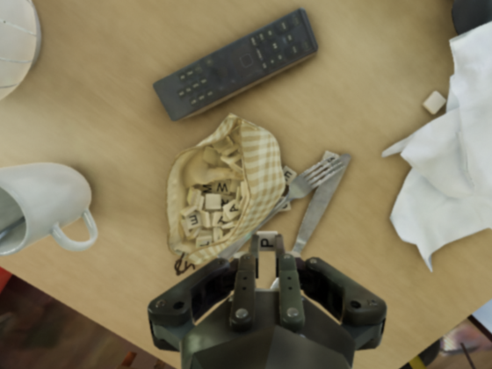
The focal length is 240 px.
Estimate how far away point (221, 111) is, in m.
0.284
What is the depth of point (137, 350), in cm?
140.0
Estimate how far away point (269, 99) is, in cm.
28.0
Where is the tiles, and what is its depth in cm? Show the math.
Pixel: (231, 208)
Edge pixels: (196, 210), (237, 217)
Span in the image = sqrt((237 - 196)^2 + (217 - 210)^2) = 42 px
True span: about 5.1 cm
Distance = focal length * true span / span in the image = 240 * 5.1 / 42 = 29.1 cm
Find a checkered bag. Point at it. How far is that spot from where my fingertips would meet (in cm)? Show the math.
Where the fingertips would meet: at (267, 244), depth: about 21.9 cm
Checkered bag: at (262, 180), depth: about 25.8 cm
Ahead = object depth - fingertip depth = 25.8 - 21.9 = 3.9 cm
Right of the fingertips: about -0.5 cm
Down from the fingertips: about -6.1 cm
Distance = sqrt(ahead^2 + right^2 + down^2) = sqrt(3.9^2 + (-0.5)^2 + (-6.1)^2) = 7.3 cm
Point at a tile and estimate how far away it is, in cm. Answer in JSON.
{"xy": [265, 243], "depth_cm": 21.4}
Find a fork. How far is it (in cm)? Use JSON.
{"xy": [294, 191], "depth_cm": 30.6}
